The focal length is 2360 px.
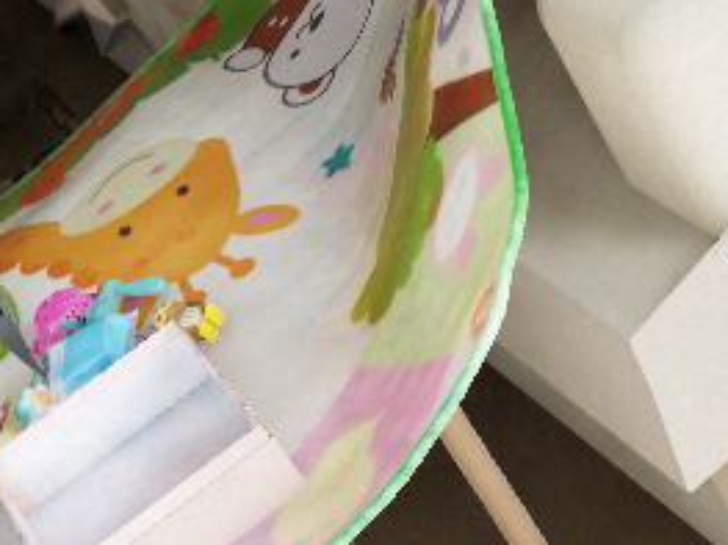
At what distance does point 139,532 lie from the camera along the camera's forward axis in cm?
173.2

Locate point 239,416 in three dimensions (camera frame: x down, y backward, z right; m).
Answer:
(0.115, -1.875, -0.099)

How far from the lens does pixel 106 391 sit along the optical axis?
1900 mm

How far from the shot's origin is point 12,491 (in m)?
1.900

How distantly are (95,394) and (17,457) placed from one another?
81 mm

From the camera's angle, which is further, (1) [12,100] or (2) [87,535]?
(1) [12,100]

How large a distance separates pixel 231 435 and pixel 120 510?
0.348 ft

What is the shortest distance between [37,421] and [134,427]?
84mm

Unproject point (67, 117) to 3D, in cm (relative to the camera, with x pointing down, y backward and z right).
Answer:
(-21.7, -329.2, -41.4)

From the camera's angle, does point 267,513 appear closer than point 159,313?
Yes

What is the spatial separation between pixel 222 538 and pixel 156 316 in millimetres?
292

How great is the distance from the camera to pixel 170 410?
1.926m

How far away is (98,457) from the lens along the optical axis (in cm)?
192.1

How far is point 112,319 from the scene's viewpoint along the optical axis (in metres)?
1.998

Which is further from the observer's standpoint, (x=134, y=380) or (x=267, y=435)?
(x=134, y=380)

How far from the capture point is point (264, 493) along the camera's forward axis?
176.0 centimetres

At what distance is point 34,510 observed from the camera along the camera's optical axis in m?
1.913

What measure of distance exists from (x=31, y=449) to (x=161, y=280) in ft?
0.770

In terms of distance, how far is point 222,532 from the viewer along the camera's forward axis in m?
1.759

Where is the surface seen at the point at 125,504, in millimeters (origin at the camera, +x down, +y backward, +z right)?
(184, -1859, -188)

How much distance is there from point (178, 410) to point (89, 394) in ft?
0.249

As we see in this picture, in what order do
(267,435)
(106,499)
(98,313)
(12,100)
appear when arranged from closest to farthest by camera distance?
(267,435)
(106,499)
(98,313)
(12,100)

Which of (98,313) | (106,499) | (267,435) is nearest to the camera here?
(267,435)
